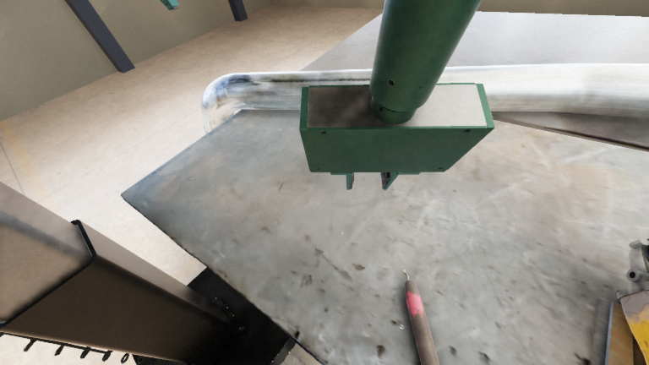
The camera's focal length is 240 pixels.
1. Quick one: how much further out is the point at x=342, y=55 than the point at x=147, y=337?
14.2 in
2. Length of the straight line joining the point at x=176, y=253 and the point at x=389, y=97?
68.2 in
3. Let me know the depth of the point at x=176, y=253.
58.8 in
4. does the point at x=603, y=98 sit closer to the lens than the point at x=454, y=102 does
no
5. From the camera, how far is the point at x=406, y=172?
10.7 in
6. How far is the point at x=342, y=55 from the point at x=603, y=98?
28.5 in
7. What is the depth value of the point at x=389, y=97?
6.1 in
